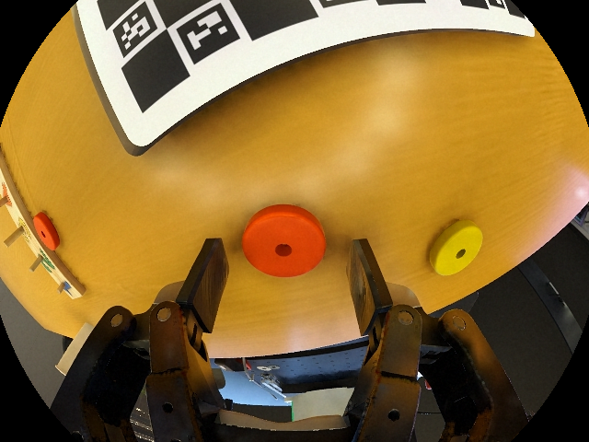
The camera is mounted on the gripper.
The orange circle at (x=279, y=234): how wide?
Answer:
3.6 centimeters.
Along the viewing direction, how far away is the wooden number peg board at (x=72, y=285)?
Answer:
12.6 centimeters.
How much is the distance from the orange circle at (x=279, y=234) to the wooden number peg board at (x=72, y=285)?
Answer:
23.7 centimeters.
